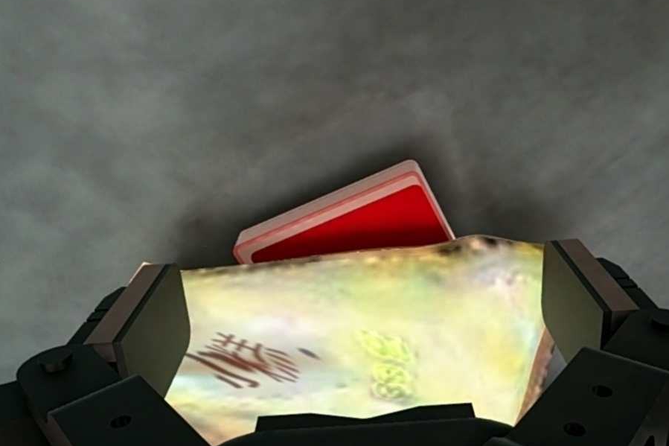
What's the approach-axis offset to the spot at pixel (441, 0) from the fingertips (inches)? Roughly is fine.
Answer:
4
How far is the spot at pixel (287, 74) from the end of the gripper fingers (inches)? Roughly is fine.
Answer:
4
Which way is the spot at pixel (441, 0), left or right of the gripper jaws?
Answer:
right
